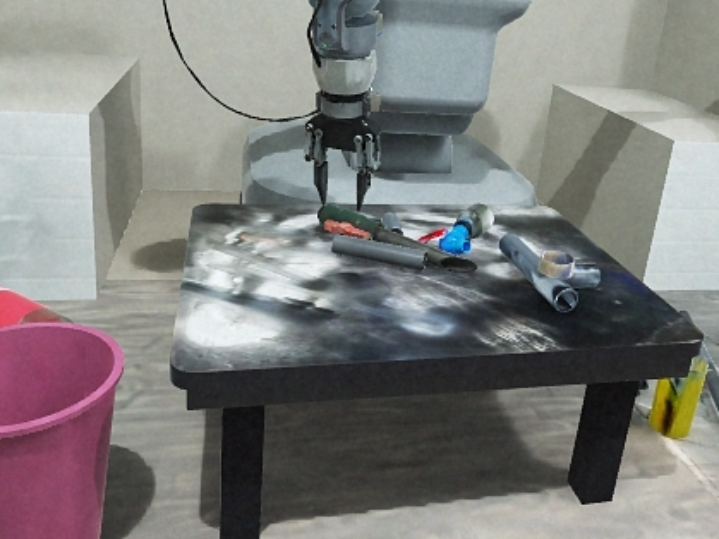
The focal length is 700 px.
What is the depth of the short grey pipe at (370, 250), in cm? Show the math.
Real span: about 12.6 cm
Edges: (333, 243), (425, 261)
Apparent span = sqrt((425 - 333)^2 + (261 - 243)^2) = 94 px
Distance from the camera = focal length * real span / apparent span = 700 * 12.6 / 94 = 93.8 cm
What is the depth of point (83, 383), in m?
0.777
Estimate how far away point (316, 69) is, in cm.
81.6
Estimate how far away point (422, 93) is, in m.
1.122
